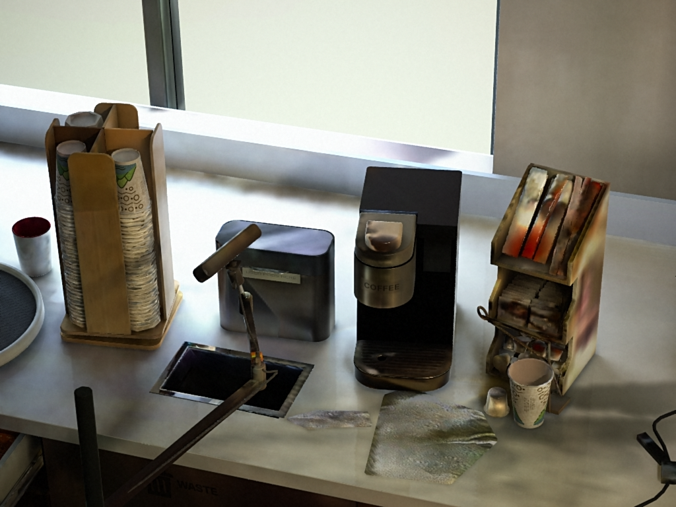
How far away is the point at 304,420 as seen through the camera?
10.980ft

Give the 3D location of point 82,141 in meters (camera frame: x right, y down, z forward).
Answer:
(-0.518, -0.227, 3.435)

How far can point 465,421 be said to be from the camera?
3.34 meters

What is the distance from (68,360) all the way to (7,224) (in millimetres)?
591

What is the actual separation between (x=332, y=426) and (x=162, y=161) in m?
0.65

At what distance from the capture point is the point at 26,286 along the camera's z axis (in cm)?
372.4

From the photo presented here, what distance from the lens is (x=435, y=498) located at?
10.334ft

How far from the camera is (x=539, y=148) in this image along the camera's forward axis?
3.89m

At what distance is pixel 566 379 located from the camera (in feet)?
11.15

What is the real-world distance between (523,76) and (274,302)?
0.79 metres

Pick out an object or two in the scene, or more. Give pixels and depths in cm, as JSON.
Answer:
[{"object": "coffee pod", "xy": [497, 409], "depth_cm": 334.8}, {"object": "white mug", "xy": [35, 264], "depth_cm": 378.0}, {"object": "coffee machine", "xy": [416, 321], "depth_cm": 347.4}, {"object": "paper cup", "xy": [527, 406], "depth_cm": 328.6}, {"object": "flat sheet", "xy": [420, 447], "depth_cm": 327.1}]

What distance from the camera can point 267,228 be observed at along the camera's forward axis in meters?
3.55

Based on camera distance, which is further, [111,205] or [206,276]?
[111,205]

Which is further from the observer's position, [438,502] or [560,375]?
[560,375]

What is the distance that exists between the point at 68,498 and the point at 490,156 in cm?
130.3

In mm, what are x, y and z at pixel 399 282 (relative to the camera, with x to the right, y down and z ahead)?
(119, 56, 3299)

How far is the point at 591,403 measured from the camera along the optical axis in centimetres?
338.8

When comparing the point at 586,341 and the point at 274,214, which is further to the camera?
the point at 274,214
